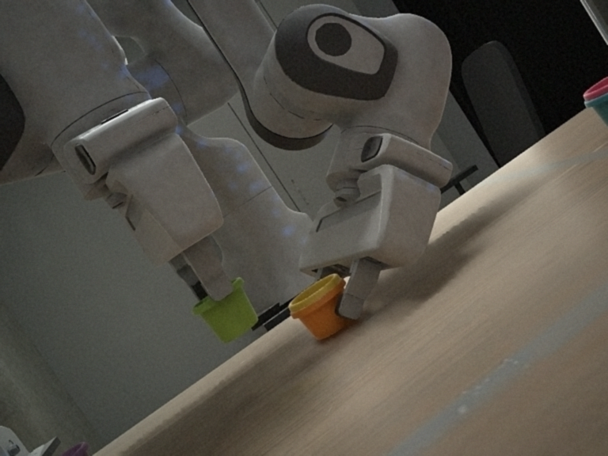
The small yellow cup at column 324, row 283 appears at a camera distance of 53.2cm.
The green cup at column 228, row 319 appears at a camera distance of 46.3cm.
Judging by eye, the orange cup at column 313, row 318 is 49.5cm from the camera.
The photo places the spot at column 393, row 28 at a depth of 54.7cm.
